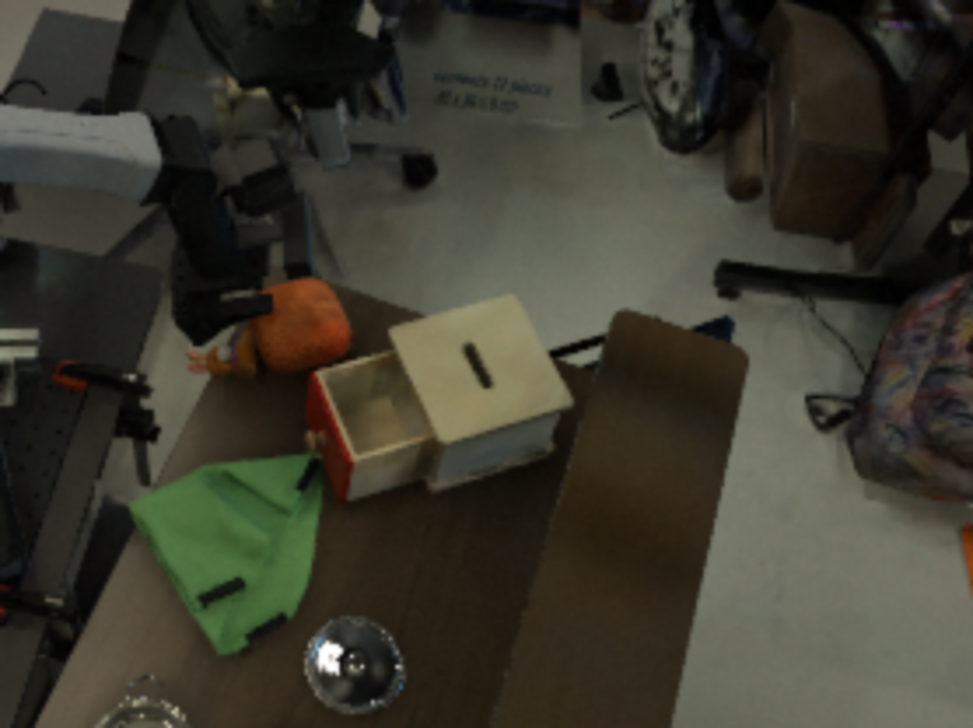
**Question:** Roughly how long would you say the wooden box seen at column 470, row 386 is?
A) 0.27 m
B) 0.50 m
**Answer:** A) 0.27 m

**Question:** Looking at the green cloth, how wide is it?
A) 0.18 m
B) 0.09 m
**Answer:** A) 0.18 m

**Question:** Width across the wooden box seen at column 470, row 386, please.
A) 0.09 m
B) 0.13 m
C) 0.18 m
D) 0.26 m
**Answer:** C) 0.18 m

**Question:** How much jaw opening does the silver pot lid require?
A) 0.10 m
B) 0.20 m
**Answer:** A) 0.10 m

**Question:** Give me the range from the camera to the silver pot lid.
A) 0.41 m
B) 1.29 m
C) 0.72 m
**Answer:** B) 1.29 m

